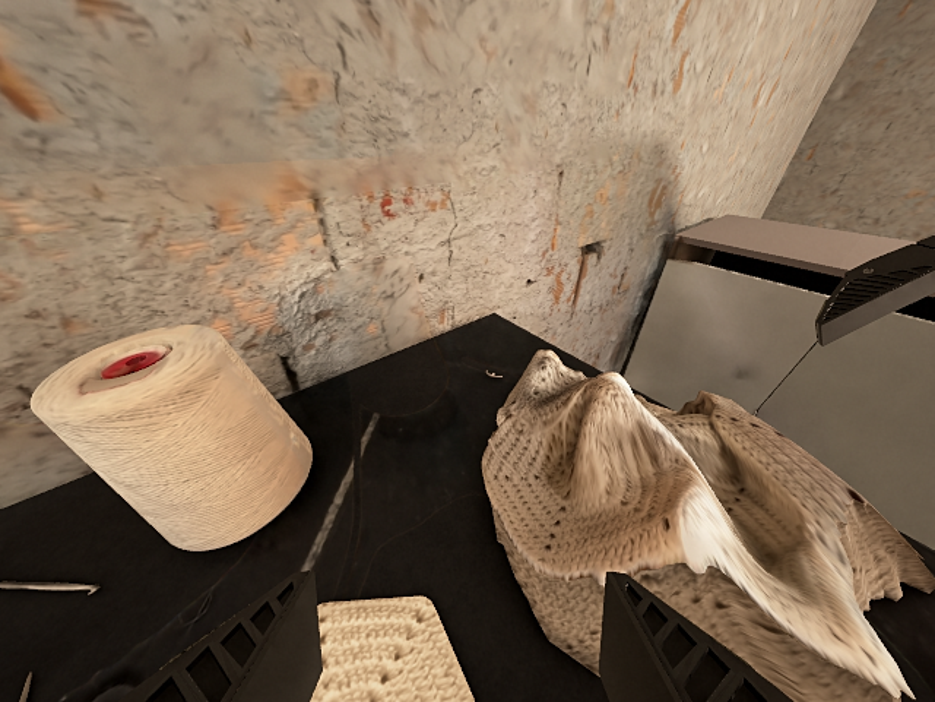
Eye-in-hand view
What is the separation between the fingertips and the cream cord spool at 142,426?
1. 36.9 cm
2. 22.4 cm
2.

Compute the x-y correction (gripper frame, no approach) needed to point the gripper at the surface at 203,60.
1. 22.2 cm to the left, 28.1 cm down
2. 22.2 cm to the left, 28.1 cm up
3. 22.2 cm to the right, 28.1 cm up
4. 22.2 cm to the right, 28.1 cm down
2.

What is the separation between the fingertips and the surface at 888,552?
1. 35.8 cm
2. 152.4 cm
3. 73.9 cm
1.

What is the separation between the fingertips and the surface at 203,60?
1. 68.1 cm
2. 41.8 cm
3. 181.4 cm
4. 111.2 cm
2.

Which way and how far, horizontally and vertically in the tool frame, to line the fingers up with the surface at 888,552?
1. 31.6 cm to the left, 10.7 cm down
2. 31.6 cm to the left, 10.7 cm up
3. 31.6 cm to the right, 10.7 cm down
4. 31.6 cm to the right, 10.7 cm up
3.

